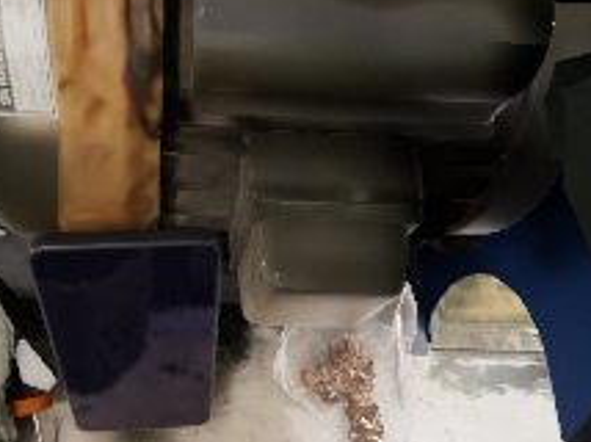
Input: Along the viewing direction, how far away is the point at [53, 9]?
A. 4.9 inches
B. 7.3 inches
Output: B. 7.3 inches
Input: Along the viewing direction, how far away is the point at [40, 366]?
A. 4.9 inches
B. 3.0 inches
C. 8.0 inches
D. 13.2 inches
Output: D. 13.2 inches
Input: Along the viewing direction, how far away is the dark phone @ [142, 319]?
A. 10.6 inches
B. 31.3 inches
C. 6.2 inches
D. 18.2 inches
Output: A. 10.6 inches
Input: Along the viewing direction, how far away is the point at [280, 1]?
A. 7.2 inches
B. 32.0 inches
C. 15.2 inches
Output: A. 7.2 inches
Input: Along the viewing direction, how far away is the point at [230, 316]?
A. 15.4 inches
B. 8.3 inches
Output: A. 15.4 inches
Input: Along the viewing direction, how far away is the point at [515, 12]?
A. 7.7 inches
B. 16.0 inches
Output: A. 7.7 inches
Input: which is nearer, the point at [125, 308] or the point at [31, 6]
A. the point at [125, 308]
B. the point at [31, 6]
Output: B. the point at [31, 6]
